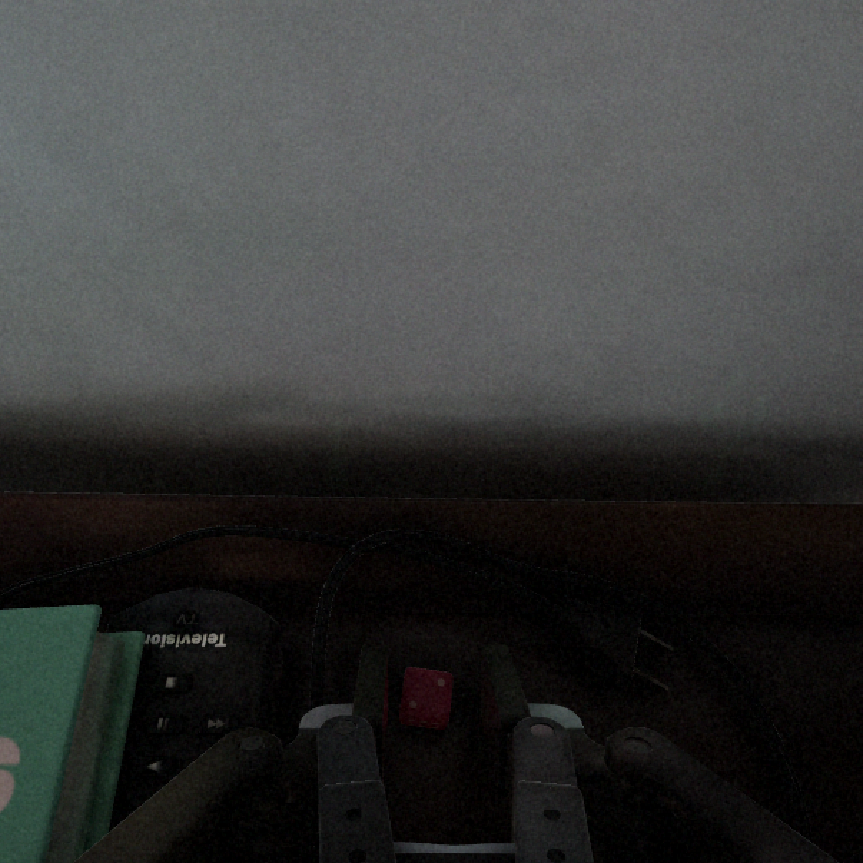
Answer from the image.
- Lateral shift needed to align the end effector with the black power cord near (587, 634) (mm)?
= right by 45
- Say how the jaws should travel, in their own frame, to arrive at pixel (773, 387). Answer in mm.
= right by 112, up by 77 and forward by 47
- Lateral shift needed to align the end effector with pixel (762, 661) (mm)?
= right by 103
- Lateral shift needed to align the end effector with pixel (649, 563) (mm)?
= right by 67
